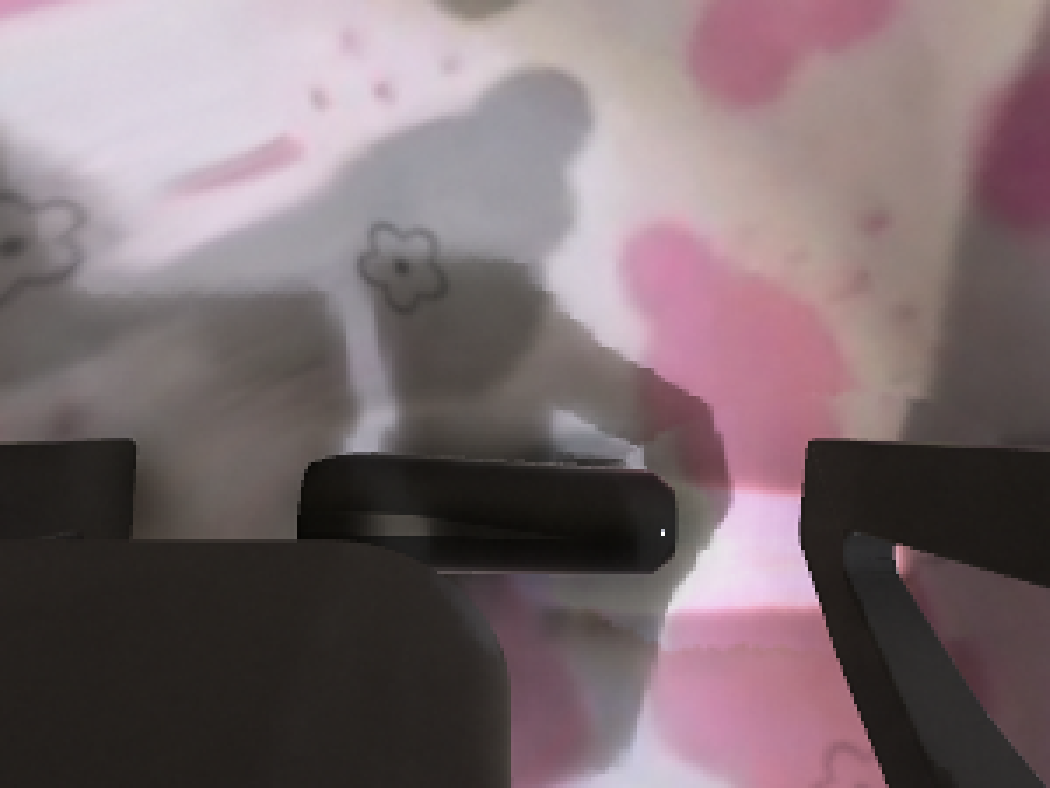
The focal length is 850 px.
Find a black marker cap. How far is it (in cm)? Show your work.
Pixel: (397, 499)
Opposite edges: (298, 505), (678, 529)
Apparent size = √((678 - 298)² + (529 - 505)²) = 381 px
Real size ≈ 5.0 cm
Distance = focal length · real size / apparent size = 850 · 5.0 / 381 = 11.2 cm
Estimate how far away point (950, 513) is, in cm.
7.3
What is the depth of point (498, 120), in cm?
12.9
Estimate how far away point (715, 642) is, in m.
0.12
